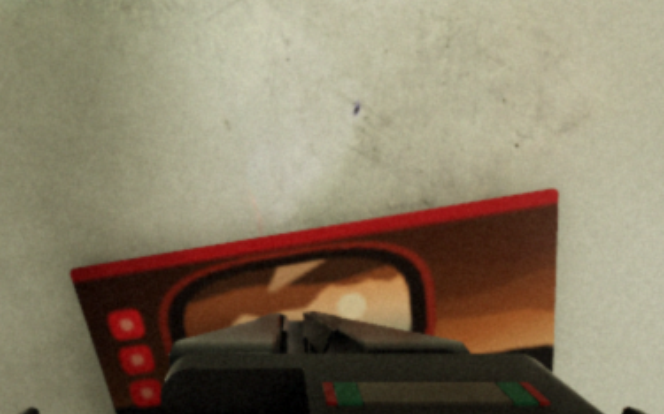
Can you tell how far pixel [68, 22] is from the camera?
I'd estimate 161 millimeters.

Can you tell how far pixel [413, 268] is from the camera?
I'd estimate 190 millimeters.

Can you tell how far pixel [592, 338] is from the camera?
I'd estimate 237 millimeters.

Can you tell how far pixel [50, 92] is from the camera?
I'd estimate 163 millimeters.

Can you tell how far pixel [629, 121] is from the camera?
I'd estimate 218 millimeters.

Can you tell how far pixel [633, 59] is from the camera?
I'd estimate 212 millimeters.

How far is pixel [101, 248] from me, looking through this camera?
Somewhere near 178 millimeters.

